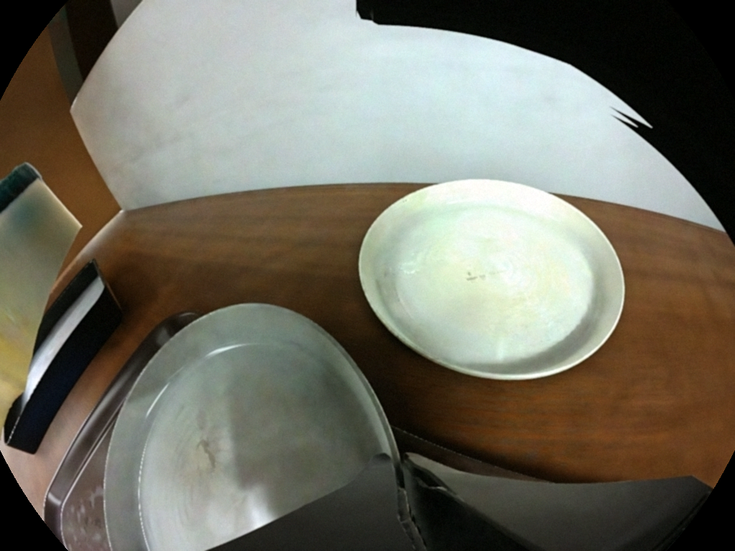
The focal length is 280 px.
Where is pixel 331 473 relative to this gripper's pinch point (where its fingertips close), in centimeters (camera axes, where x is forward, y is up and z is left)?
(1.0, -1.0, 2.1)

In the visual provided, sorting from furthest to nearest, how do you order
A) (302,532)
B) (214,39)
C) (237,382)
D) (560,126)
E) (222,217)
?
(222,217) > (214,39) > (560,126) > (237,382) > (302,532)

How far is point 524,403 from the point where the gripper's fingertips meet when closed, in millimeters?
87

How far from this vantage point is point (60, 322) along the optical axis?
0.785 feet

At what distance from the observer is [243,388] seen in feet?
0.400

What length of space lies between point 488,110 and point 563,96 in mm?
75

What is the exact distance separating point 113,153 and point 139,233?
9.94 inches

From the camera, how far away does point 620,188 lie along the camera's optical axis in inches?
7.83

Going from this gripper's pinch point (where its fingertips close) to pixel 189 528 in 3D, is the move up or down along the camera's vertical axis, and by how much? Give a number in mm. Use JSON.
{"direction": "down", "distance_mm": 59}

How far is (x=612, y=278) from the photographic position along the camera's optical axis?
13.7 centimetres

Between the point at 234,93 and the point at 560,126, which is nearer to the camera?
the point at 560,126

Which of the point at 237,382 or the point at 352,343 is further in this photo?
the point at 352,343

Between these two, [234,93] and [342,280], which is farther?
[234,93]

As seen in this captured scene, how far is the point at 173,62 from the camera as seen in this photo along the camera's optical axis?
0.237 m

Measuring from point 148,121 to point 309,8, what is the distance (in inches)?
13.83

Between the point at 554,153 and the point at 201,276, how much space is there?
37.1 cm

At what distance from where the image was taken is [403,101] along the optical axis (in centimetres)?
23.0

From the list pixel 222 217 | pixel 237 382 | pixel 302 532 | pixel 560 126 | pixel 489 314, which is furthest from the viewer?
pixel 222 217

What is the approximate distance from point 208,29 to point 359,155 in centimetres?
25.4

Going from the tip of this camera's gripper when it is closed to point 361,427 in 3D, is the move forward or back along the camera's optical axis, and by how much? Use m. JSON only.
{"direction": "forward", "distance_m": 0.019}

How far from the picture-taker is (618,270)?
0.133 metres

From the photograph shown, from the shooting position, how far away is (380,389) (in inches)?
5.65

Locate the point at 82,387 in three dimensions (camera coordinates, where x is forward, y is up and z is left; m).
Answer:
(0.170, -0.120, 0.305)

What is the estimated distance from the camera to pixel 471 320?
157mm

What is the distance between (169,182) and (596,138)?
0.645 m

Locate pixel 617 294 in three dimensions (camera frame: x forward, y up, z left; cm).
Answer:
(12.5, -1.2, -15.5)

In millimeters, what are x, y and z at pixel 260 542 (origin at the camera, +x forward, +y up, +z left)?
(17, -26, 10)
